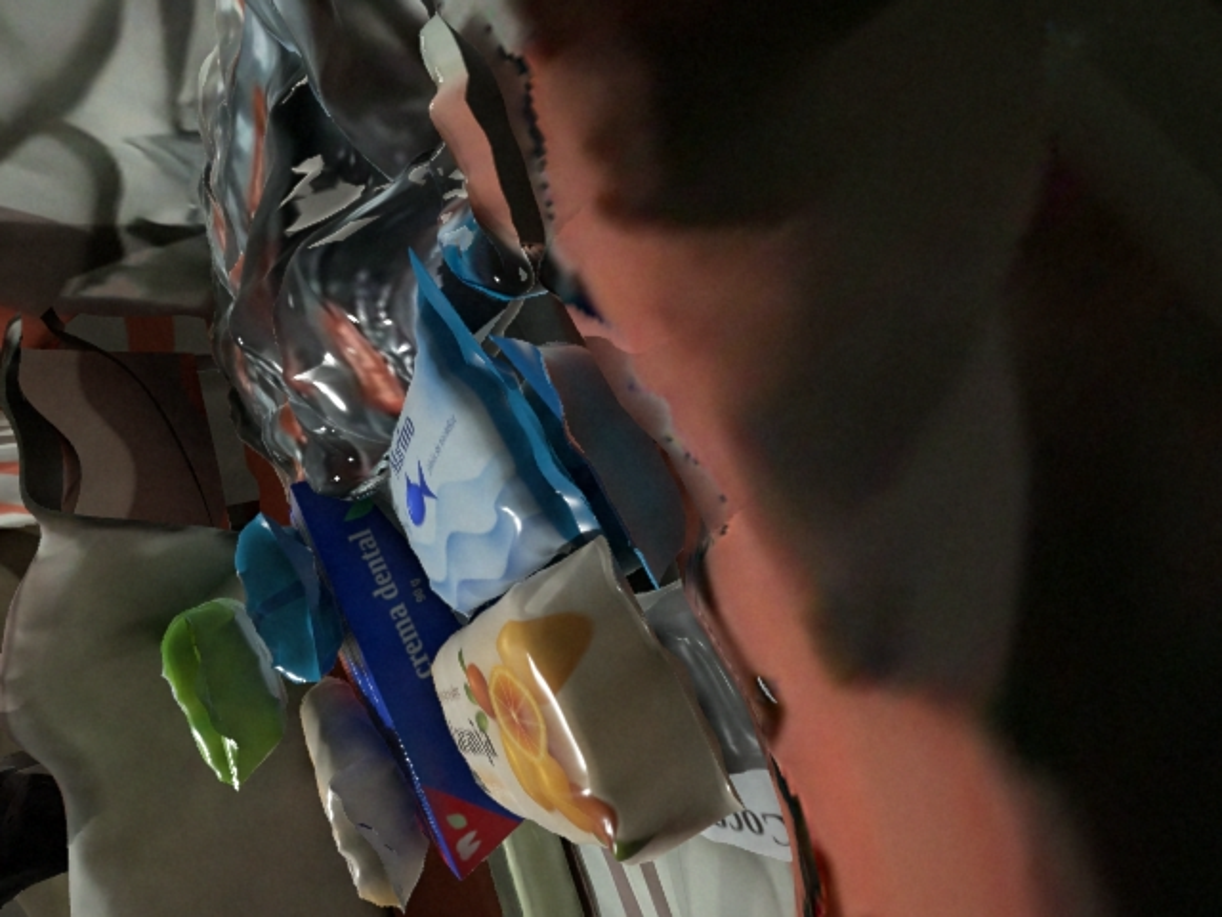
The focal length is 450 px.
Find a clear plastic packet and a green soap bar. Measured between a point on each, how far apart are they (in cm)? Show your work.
Clear plastic packet: pixel (214, 88), depth ≈ 17.1 cm
Green soap bar: pixel (207, 686), depth ≈ 14.6 cm
Difference in the image plane ≈ 21.7 cm
Depth difference = 17.1 − 14.6 = 2.5 cm
Straight-line distance = √(difference in the image plane² + depth difference²) = √(21.7² + 2.5²) = 21.8 cm
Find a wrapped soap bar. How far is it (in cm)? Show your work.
Position in the image: (264, 575)
Opposite edges: (251, 521), (322, 676)
Size in the image = √((322 − 251)² + (676 − 521)²) = 170 px
True size ≈ 6.0 cm
Depth = focal length × true size / size in the image = 450 × 6.0 / 170 = 15.9 cm
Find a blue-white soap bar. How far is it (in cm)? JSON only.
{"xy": [474, 423], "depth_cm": 10.0}
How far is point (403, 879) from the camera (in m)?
0.16
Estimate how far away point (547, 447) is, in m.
0.09
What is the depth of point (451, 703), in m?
0.14
